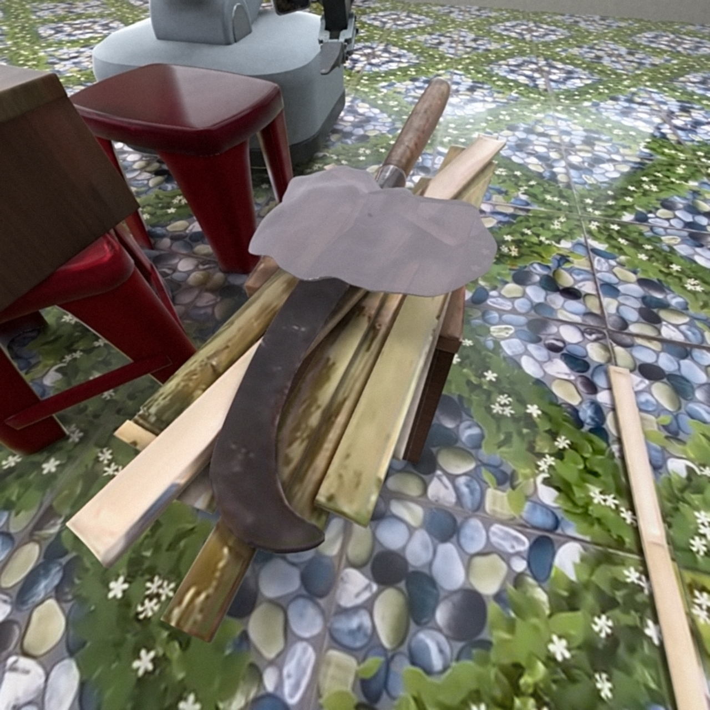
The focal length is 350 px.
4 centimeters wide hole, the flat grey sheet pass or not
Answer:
no
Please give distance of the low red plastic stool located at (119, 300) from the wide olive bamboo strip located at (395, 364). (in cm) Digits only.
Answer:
37.4
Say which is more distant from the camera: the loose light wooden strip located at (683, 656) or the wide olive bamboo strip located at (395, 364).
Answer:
loose light wooden strip
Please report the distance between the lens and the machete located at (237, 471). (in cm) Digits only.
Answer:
21.8
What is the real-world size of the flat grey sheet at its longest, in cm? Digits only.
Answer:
17.8
